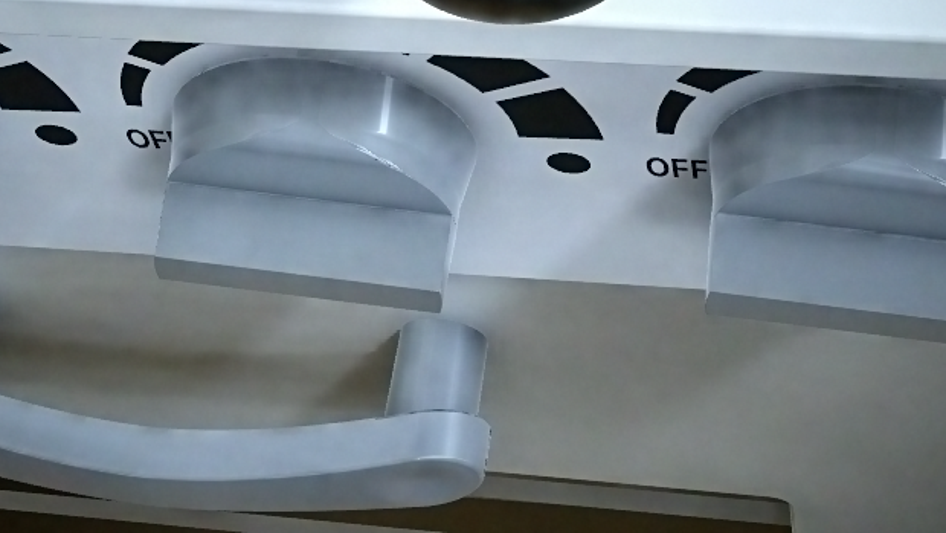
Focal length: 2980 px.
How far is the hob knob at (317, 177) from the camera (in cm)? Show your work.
Real size ≈ 3.8 cm
Opposite edges: (171, 159), (463, 195)
Size in the image = sqrt((463 - 171)^2 + (195 - 159)^2) = 294 px
Depth = focal length * real size / size in the image = 2980 * 3.8 / 294 = 38.5 cm
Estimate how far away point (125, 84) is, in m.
0.391
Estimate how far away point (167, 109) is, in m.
0.396
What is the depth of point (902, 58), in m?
0.327
